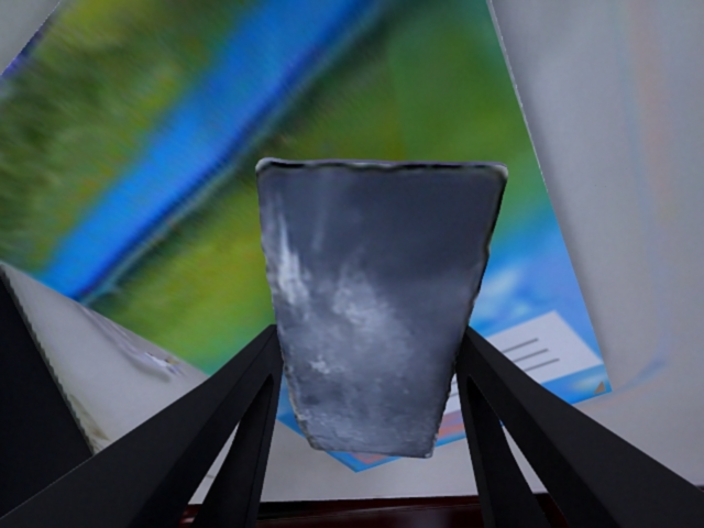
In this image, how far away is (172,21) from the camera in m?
0.086

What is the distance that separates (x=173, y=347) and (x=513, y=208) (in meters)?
0.150

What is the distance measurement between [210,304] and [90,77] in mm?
84

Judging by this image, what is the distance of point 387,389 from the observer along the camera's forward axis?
123 millimetres

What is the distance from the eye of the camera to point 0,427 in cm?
17.4

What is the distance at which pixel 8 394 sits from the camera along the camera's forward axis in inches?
6.91

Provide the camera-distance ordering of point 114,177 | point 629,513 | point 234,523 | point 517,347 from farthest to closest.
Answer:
point 517,347 → point 114,177 → point 234,523 → point 629,513

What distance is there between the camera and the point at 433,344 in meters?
0.106

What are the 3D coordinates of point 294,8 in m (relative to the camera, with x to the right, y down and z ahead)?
(-0.014, -0.063, 0.086)

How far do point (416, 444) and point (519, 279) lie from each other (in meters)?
0.081

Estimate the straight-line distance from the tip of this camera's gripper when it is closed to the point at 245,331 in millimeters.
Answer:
67

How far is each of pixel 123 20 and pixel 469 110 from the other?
0.092 m

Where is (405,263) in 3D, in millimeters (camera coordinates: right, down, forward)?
(13, 0, 86)

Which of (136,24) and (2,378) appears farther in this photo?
(2,378)

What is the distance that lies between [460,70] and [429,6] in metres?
0.018

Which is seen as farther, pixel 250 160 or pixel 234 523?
pixel 250 160

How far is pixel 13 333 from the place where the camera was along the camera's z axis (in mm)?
173

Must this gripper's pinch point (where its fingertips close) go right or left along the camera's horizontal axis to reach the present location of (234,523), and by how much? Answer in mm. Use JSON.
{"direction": "left", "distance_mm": 33}

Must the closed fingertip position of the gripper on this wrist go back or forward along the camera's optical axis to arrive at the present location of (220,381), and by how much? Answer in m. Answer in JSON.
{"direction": "back", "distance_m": 0.036}

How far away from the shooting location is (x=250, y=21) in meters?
0.087

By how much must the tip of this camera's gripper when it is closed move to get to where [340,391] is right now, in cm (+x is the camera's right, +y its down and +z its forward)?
(-0.9, 2.1, 1.3)

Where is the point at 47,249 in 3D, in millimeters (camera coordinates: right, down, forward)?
(-103, -5, 119)

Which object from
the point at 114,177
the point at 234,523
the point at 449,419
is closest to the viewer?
the point at 234,523

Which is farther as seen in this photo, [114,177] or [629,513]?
[114,177]

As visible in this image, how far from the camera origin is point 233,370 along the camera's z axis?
0.265 ft

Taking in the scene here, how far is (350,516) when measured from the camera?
65.2cm

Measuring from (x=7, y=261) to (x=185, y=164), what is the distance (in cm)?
7.3
